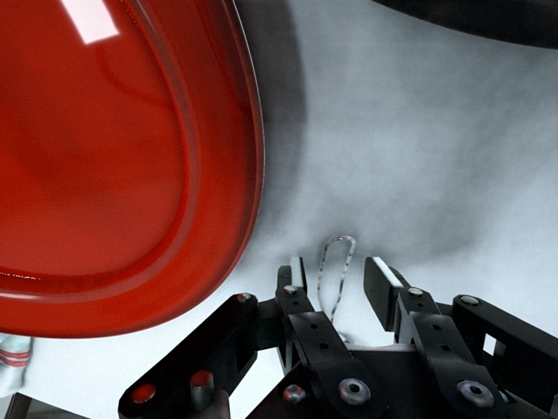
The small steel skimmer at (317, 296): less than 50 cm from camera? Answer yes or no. Yes.
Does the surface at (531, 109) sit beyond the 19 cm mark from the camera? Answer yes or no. No.
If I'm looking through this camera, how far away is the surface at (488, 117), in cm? 12.1
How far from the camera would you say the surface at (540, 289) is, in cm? 18.4
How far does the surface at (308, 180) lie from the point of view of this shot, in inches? 5.5
